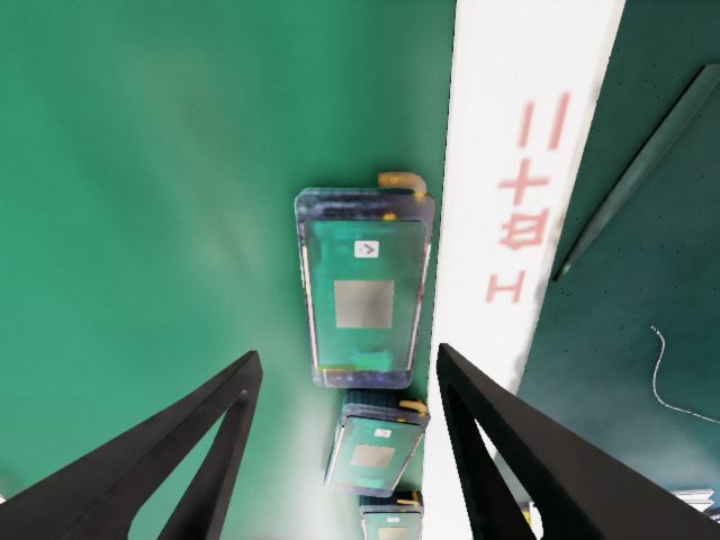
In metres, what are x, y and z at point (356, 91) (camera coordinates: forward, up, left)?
(0.099, 0.065, 0.001)

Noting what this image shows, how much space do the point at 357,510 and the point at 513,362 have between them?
8.75 inches

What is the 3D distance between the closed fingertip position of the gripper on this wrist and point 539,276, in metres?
0.100

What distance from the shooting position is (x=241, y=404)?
3.85 inches

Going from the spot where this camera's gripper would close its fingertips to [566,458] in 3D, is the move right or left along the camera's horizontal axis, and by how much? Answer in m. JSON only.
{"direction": "right", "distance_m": 0.043}

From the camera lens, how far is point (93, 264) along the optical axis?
0.442 feet

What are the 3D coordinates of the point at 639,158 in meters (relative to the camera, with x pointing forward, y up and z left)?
(0.106, 0.044, -0.109)

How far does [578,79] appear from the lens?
0.308ft

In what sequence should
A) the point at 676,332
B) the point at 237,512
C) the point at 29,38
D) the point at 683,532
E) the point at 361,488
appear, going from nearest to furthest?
1. the point at 683,532
2. the point at 29,38
3. the point at 676,332
4. the point at 361,488
5. the point at 237,512

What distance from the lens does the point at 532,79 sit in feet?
0.309

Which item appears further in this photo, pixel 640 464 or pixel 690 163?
pixel 640 464

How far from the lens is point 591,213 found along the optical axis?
119 millimetres

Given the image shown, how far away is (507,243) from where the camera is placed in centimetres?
12.4

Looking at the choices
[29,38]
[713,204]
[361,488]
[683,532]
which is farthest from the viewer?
[361,488]

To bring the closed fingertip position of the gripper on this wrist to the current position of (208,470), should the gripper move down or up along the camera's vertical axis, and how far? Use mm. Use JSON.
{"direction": "down", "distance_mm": 27}

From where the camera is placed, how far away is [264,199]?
0.118 metres

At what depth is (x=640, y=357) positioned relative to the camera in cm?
16.0

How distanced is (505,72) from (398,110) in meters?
0.037

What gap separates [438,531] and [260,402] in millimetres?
246

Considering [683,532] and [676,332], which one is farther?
[676,332]

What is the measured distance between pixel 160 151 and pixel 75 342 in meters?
0.136

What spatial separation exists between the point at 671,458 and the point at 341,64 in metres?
0.349

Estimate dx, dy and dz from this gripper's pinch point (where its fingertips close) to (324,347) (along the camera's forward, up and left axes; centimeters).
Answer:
(2.9, -0.4, 1.3)

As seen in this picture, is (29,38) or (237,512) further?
(237,512)

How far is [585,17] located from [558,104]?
2.3cm

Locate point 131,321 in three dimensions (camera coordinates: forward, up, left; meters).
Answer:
(0.152, -0.029, 0.128)

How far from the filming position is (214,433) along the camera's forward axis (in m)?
0.203
